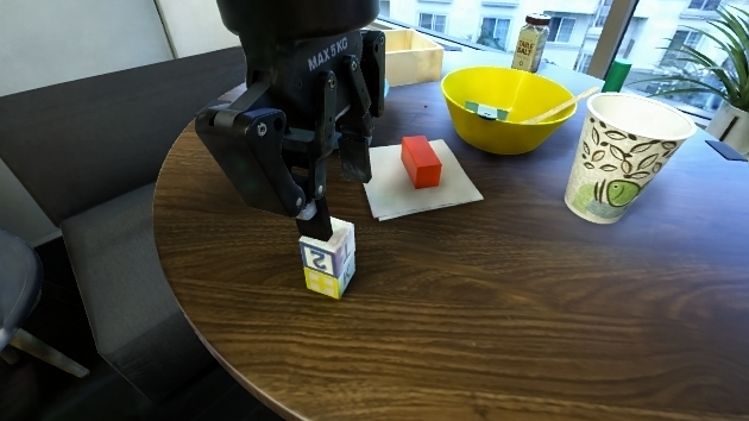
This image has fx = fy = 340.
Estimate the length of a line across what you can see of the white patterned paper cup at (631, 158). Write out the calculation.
Actual size ≈ 12.7 cm
Endpoints: (616, 221), (646, 97)
Apparent size = √((646 - 616)² + (221 - 97)²) = 128 px
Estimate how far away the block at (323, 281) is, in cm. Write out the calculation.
Actual size ≈ 3.7 cm
Endpoints: (306, 286), (352, 274)
Apparent size = √((352 - 306)² + (286 - 274)²) = 48 px
Distance from the camera = focal length · actual size / apparent size = 340 · 3.7 / 48 = 26.2 cm
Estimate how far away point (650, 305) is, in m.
0.283
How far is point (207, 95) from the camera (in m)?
1.367
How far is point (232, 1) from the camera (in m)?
0.135
